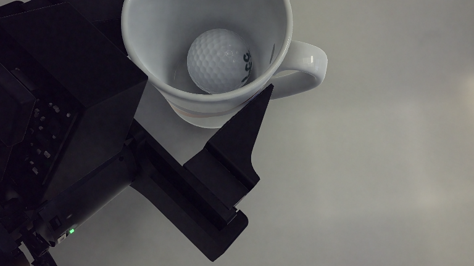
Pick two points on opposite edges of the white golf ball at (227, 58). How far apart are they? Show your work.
True size ≈ 4.2 cm
Opposite edges: (187, 68), (251, 53)
Apparent size = √((251 − 187)² + (68 − 53)²) = 66 px
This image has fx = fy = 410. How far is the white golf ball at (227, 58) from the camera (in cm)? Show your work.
Distance from the camera = focal length × true size ÷ apparent size = 410 × 4.2 ÷ 66 = 26.1 cm
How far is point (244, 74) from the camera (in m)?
0.258
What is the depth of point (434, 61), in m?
0.325
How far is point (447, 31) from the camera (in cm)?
33.1
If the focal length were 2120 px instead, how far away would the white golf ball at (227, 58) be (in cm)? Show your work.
Distance from the camera = focal length × true size ÷ apparent size = 2120 × 4.2 ÷ 66 = 134.9 cm
